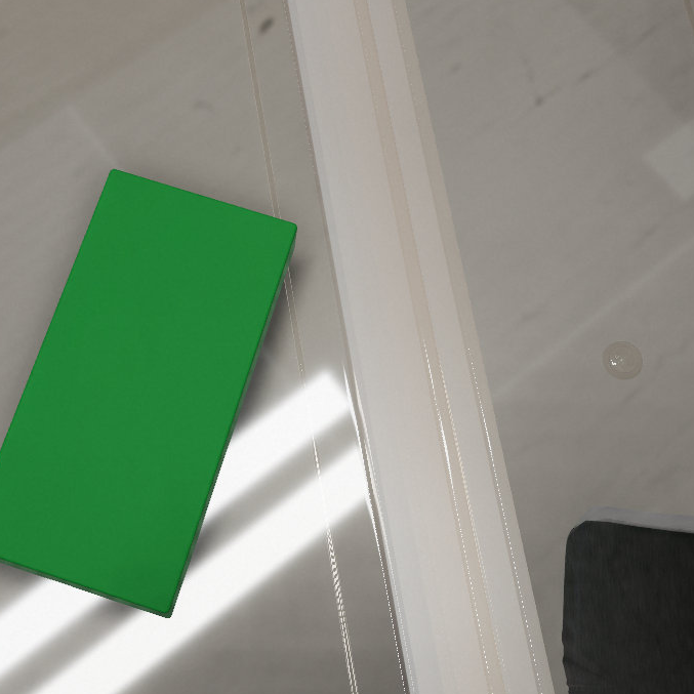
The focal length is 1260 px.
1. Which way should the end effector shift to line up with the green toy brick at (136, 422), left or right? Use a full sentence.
In this image, the green toy brick at (136, 422) sits on the gripper's left.
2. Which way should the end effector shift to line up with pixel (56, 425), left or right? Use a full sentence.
In this image, pixel (56, 425) sits on the gripper's left.
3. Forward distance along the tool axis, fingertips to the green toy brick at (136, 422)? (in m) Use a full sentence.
The forward distance from the fingertips along the gripper's pointing direction to the green toy brick at (136, 422) is 0.079 metres.
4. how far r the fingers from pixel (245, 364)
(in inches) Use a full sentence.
From the fingertips, the distance to pixel (245, 364) comes to 4.0 inches.
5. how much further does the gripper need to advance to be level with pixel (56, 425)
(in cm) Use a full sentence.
Moving straight along its axis, the tool tip reaches the level of pixel (56, 425) after 7.9 centimetres.
